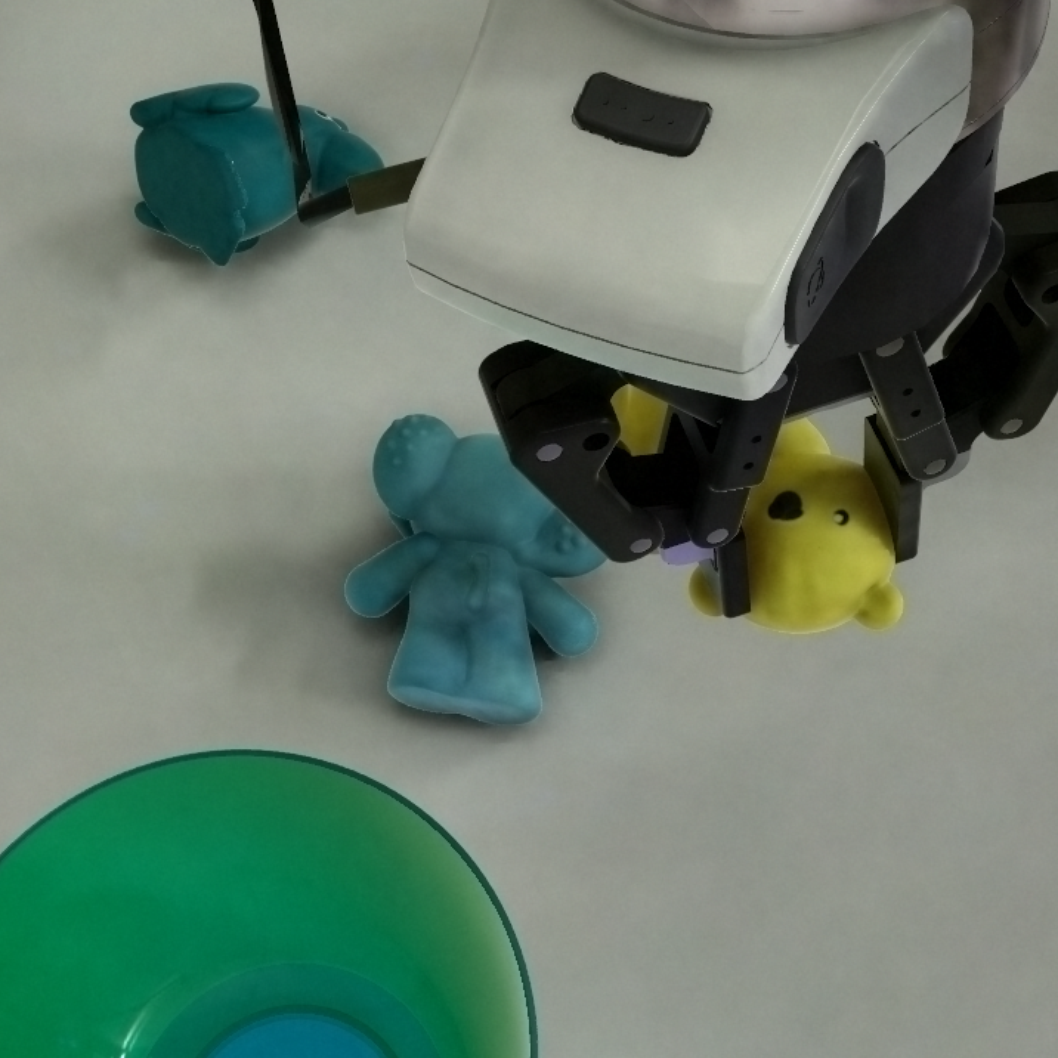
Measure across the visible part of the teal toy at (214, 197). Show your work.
Real size ≈ 5.7 cm
Endpoints: (203, 85), (221, 265)
Size in the image = √((221 − 203)² + (265 − 85)²) = 181 px
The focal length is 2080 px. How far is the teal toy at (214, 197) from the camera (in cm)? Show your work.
Distance = focal length × real size / size in the image = 2080 × 5.7 / 181 = 65.5 cm
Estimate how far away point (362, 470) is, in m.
0.644
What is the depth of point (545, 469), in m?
0.434
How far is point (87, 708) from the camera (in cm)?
61.9
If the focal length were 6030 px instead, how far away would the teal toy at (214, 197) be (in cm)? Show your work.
Distance = focal length × real size / size in the image = 6030 × 5.7 / 181 = 189.9 cm
